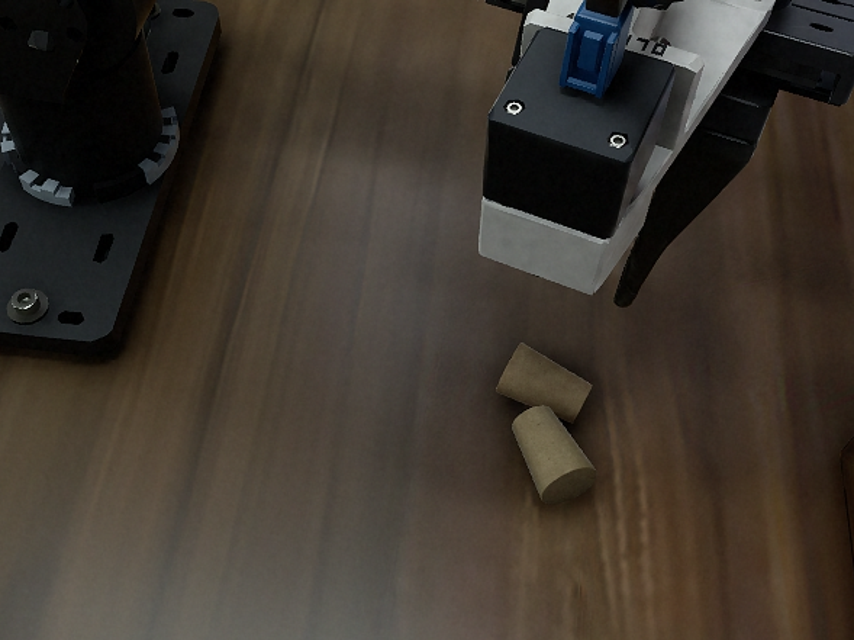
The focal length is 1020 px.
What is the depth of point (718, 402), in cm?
38.5
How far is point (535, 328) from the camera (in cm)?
40.5
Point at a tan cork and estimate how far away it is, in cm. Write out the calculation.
Pixel: (564, 398)
Opposite edges: (506, 365), (582, 404)
Size in pixels = sqrt((582 - 506)^2 + (404 - 365)^2) = 85 px
Actual size: about 3.1 cm
Distance from the camera = focal length * actual size / size in pixels = 1020 * 3.1 / 85 = 37.2 cm
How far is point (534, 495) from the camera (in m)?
0.365
